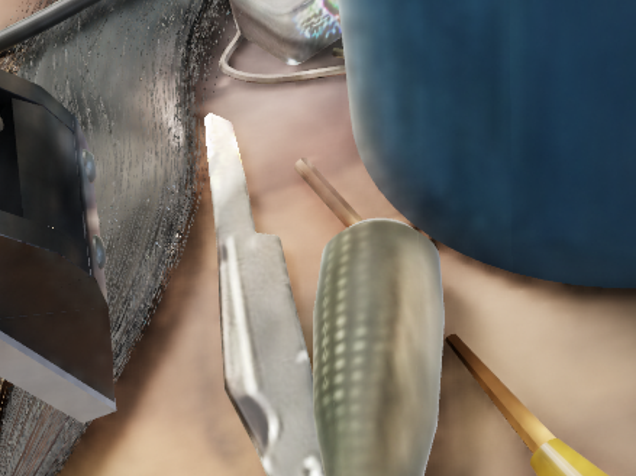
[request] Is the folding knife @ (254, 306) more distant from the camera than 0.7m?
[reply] No
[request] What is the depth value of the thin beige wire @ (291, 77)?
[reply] 0.366m
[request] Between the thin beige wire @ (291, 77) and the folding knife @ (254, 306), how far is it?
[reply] 0.100m
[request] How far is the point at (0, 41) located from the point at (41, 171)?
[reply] 0.263m
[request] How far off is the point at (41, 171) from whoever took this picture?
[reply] 0.132m
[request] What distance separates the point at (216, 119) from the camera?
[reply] 0.354m
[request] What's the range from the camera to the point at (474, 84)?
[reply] 0.256m
